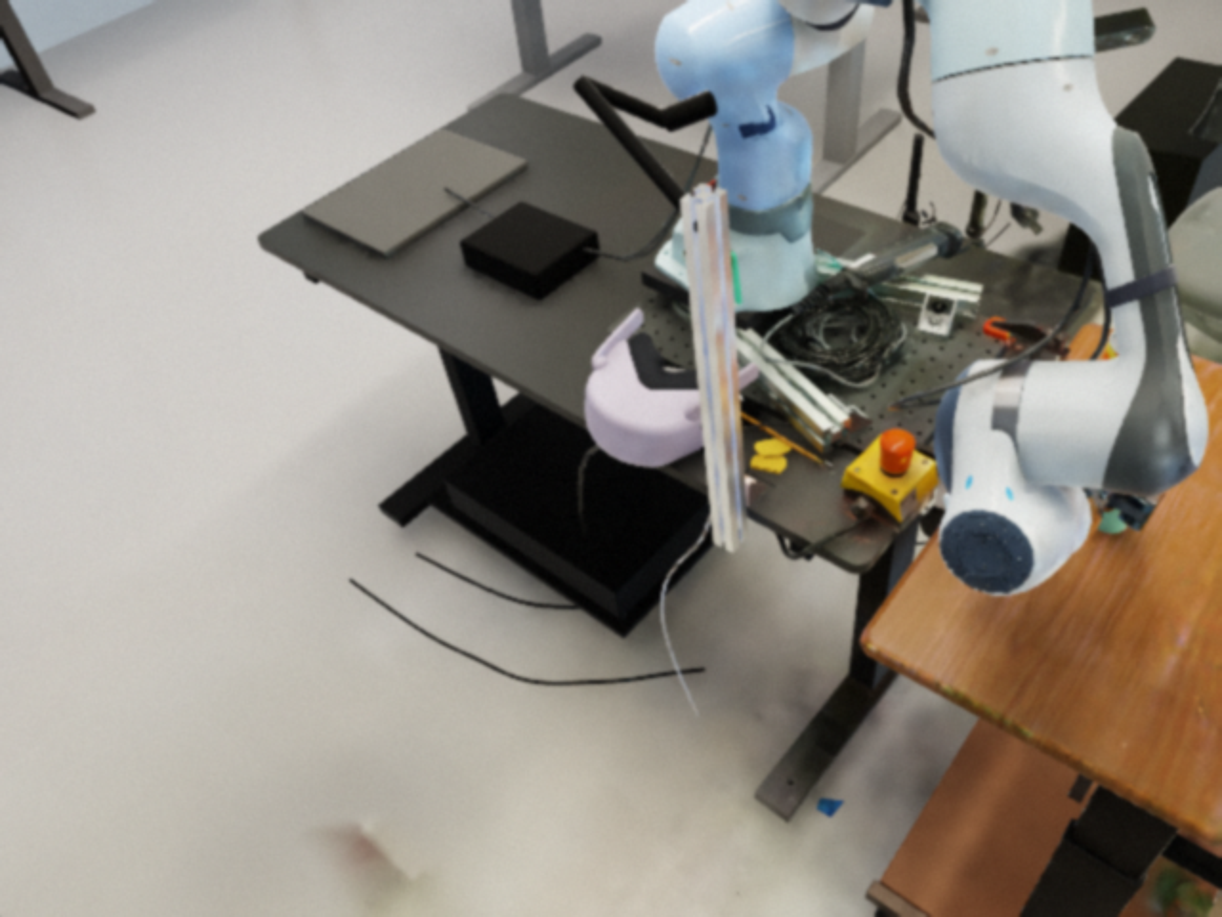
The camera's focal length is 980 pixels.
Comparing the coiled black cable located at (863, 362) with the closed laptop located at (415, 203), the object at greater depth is the closed laptop.
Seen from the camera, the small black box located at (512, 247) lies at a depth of 1.5 metres.
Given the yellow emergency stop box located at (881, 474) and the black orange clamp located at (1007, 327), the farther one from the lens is the black orange clamp.
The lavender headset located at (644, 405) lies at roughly 1.2 metres from the camera.
